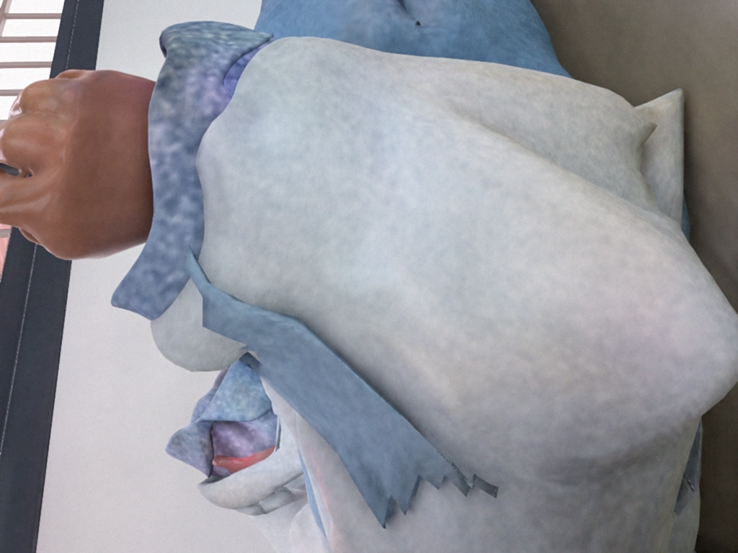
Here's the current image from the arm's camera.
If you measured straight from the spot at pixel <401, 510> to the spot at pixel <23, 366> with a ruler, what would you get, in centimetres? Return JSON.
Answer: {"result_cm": 93.9}
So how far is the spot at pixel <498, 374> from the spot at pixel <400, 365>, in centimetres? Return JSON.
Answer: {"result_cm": 1.8}
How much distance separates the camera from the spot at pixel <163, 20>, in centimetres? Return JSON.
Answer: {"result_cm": 159.7}
